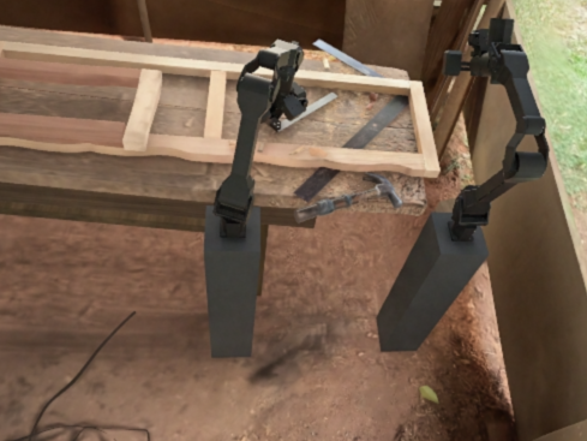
**The try square seen at (276, 125) — depth? Round it.**
158 cm

**In this picture, how far from the camera is the point at (445, 55)? Round it.**
134 cm

**How far does the camera sit from the dark flat metal strip seen at (369, 135)? Round it.**
162 cm

